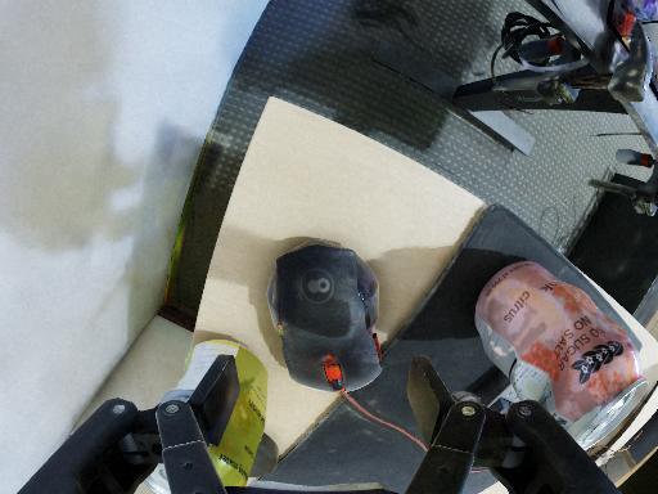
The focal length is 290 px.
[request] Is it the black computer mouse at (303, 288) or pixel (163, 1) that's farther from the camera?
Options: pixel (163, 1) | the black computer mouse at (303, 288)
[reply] pixel (163, 1)
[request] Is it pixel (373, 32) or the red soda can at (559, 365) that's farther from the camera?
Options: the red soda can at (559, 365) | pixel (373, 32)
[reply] pixel (373, 32)
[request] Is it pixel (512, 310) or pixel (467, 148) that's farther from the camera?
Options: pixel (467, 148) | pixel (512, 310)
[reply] pixel (467, 148)
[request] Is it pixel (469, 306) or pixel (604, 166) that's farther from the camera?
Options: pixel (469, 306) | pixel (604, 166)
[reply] pixel (604, 166)
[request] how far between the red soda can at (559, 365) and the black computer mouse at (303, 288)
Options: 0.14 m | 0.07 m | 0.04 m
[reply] 0.14 m
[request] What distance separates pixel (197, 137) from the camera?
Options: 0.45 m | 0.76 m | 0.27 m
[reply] 0.76 m
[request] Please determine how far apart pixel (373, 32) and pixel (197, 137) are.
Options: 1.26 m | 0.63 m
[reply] 0.63 m
